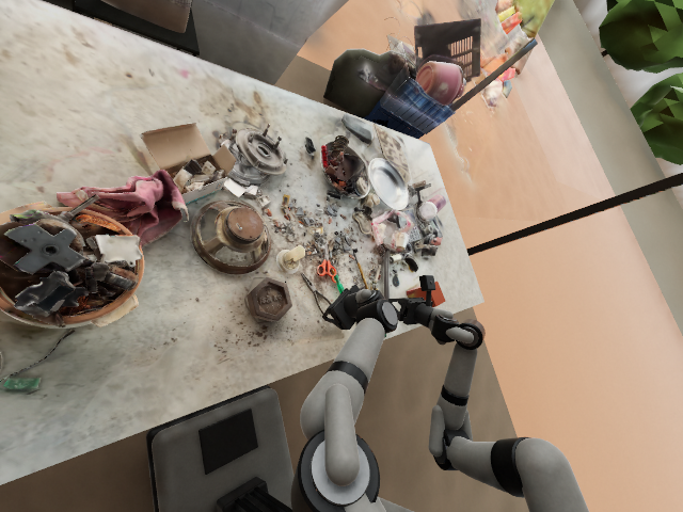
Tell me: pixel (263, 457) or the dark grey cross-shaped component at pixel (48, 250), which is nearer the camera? the dark grey cross-shaped component at pixel (48, 250)
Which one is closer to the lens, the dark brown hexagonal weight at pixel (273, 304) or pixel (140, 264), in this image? pixel (140, 264)
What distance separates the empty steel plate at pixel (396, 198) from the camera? ~50.6 in
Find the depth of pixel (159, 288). ~24.5 in
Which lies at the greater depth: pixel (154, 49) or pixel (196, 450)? pixel (196, 450)
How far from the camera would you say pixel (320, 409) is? ~13.9 in
